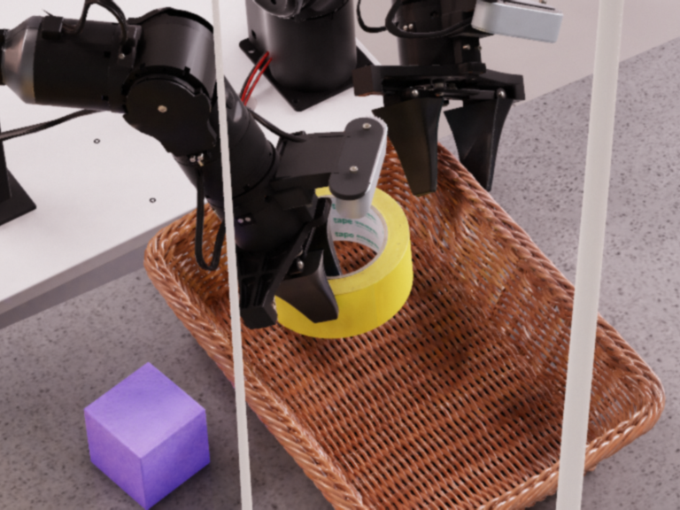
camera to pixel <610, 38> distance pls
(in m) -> 1.03 m
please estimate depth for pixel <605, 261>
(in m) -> 2.08 m
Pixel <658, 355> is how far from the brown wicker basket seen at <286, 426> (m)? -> 0.29 m
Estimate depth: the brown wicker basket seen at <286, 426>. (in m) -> 1.91 m
